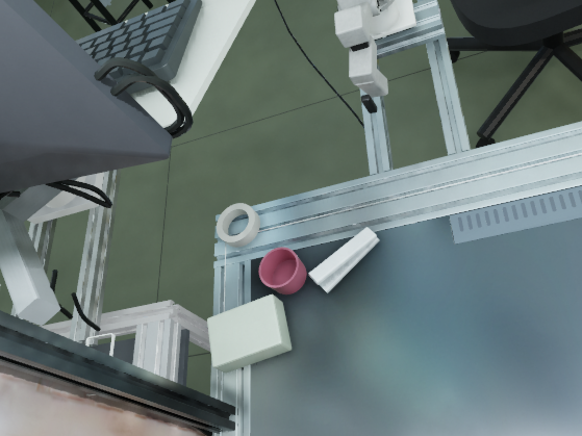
**closer one? the tape roll at (x=241, y=208) / the white elongated block at (x=335, y=268)
Format: JSON**
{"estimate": "white elongated block"}

**The pink tub at (x=284, y=278) is how far from the camera (centimetres)? Format: JSON**
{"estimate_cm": 82.0}

**Please give distance of the spot at pixel (x=440, y=300) from the pale box at (x=230, y=345). Report lengths in centimetres. Format: JSON**
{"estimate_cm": 27.0}

**What depth does the camera see the pale box at (x=230, y=345) at (centimetres)? Format: JSON**
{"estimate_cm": 77.0}

**nearer the camera? the spot at pixel (x=564, y=226) or the spot at pixel (x=244, y=302)
Format: JSON**
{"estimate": "spot at pixel (x=564, y=226)"}

**How far from the camera would you say the spot at pixel (x=425, y=207) is (centimetres)? Format: JSON**
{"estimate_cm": 78.6}

**Which of the spot at pixel (x=86, y=418) and the spot at pixel (x=440, y=300) is at the front, depth-wise? Format: JSON**
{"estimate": "spot at pixel (x=86, y=418)"}

